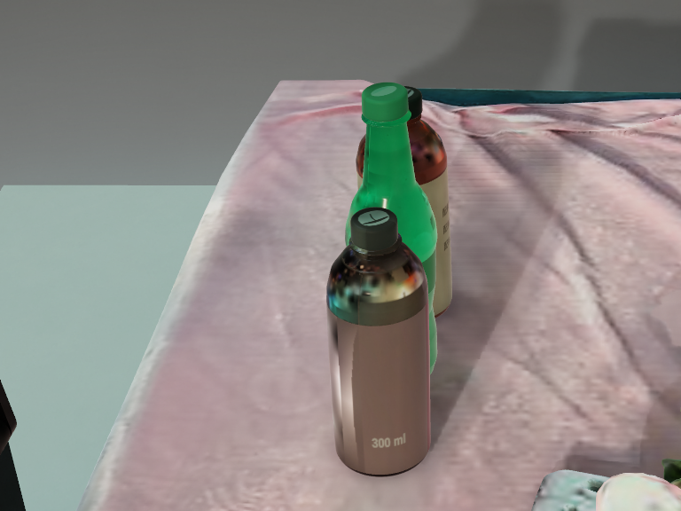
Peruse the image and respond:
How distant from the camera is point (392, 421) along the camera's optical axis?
0.904 meters

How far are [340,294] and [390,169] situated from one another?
0.103 meters

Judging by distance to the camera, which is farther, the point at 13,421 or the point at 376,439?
the point at 376,439

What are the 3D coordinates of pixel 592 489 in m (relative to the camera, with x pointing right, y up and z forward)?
(0.162, -0.150, 0.901)

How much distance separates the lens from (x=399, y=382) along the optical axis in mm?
888

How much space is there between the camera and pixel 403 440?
36.08 inches

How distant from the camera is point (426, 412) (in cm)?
92.3

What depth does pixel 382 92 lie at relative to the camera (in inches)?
35.52

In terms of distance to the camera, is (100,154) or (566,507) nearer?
(566,507)

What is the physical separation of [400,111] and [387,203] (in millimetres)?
65

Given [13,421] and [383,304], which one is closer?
[13,421]

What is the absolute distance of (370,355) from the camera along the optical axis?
0.873 meters

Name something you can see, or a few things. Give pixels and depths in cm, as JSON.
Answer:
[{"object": "brown bottle", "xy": [375, 365], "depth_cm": 87.7}]

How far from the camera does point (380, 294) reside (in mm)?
850

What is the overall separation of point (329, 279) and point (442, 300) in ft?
0.710

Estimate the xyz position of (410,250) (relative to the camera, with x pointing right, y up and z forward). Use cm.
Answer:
(4.3, 0.3, 87.0)

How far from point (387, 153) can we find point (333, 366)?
5.62 inches

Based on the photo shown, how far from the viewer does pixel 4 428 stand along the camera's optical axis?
44.6 centimetres
